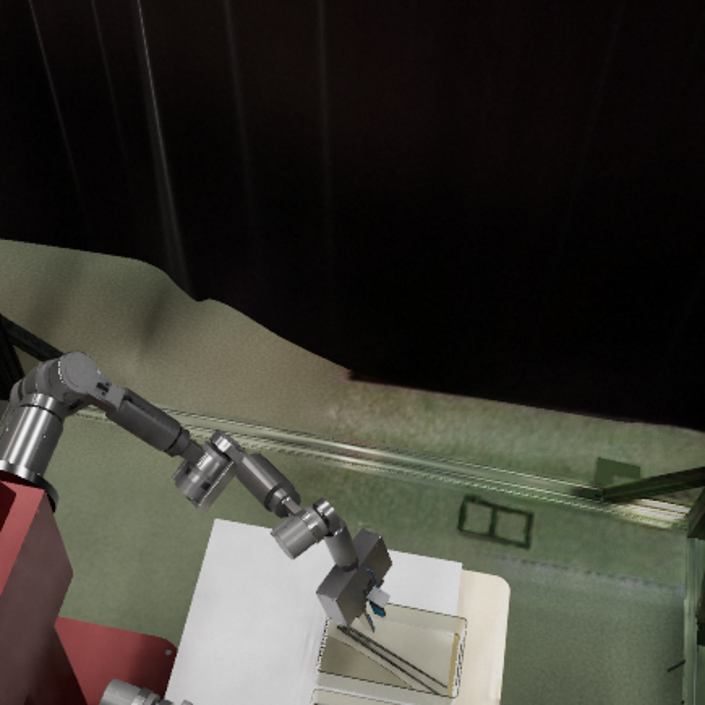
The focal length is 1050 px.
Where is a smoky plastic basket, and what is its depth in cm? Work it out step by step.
Location: (402, 624)
Opposite edges: (322, 638), (461, 665)
Size in pixels = sqrt((461 - 322)**2 + (665 - 638)**2) = 142 px
Actual size ~ 26.5 cm
Distance = focal length * actual size / size in pixels = 1050 * 26.5 / 142 = 196.0 cm
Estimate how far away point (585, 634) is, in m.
2.720
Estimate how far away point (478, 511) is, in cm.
291.2
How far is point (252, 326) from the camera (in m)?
3.234
